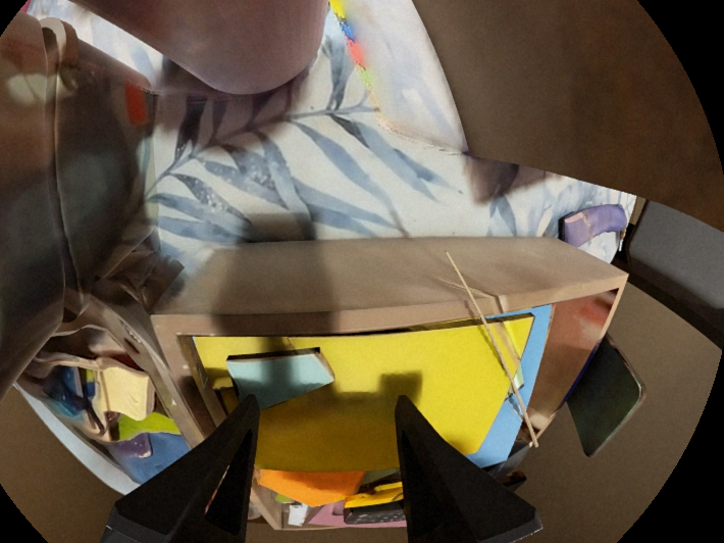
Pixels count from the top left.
Query: In camera terms, does the TCP go up or down to point at the pale blue tile shard at 307,371? Use a full sentence.
Result: From the wrist cam's viewpoint, getting the tool on the pale blue tile shard at 307,371 means going up.
Query: How far away along the pointing direction is the pale blue tile shard at 307,371 from the gripper fingertips? Use a full sentence.
Result: Along where the gripper points, the separation between its tips and the pale blue tile shard at 307,371 is 0.008 m.
Query: In the gripper's own coordinates, how far up or down is the point at 522,394 from its approach axis? Use a full sentence.
Result: Seen from the wrist camera, the point at 522,394 sits off the gripper axis vertically, at 0.059 m down.
Query: Lateral offset direction of the point at 413,390 relative to the TCP: left or right? Use a full sentence.
Result: To reach the point at 413,390, the hand has to go right.
Query: Where do I need to move, side to side and up and down, to be pointing at the point at 170,278? Use a full sentence.
Result: Lining the jaws up with the point at 170,278 requires a translation of 0.093 m left and 0.032 m up.
Query: distance left right from fingers to the pale blue tile shard at 307,371? Use a full sentence.
Result: In the left-right direction, the pale blue tile shard at 307,371 is displaced from the claw by 0.008 m left.
Query: In the left-right direction, how far is the point at 522,394 from the fingers? Use a full sentence.
Result: To be in line with the point at 522,394, the fingertips should slide 0.149 m right.
Query: Find the depth of the point at 413,390. Use a full sentence.
Result: The estimated depth of the point at 413,390 from the camera is 0.119 m.
